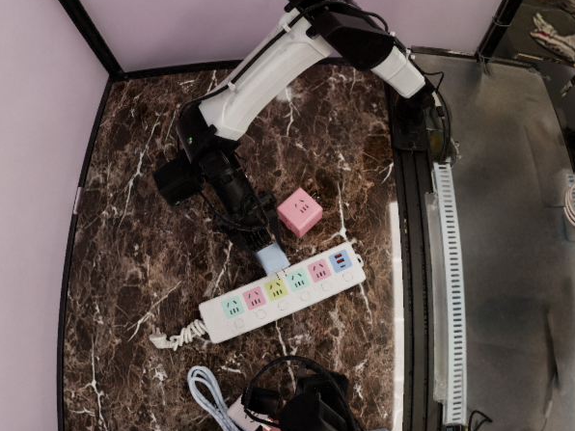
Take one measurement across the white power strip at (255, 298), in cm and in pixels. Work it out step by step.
Real size ~ 7.8 cm
Endpoints: (249, 283), (266, 323)
Apparent size = sqrt((266 - 249)**2 + (323 - 283)**2) = 43 px
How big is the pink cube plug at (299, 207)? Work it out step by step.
Real size ~ 6.9 cm
Endpoints: (289, 196), (314, 223)
Apparent size = sqrt((314 - 289)**2 + (223 - 196)**2) = 37 px
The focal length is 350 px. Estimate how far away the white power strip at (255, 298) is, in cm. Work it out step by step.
Depth = focal length * real size / apparent size = 350 * 7.8 / 43 = 63.5 cm
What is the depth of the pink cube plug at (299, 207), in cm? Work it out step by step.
Depth = focal length * real size / apparent size = 350 * 6.9 / 37 = 65.3 cm
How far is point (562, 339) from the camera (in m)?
0.571
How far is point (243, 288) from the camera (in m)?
0.617
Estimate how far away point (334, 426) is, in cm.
33.9
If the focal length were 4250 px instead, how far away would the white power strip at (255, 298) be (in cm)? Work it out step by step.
Depth = focal length * real size / apparent size = 4250 * 7.8 / 43 = 770.9 cm
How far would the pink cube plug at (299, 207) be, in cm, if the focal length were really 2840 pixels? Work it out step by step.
Depth = focal length * real size / apparent size = 2840 * 6.9 / 37 = 529.6 cm
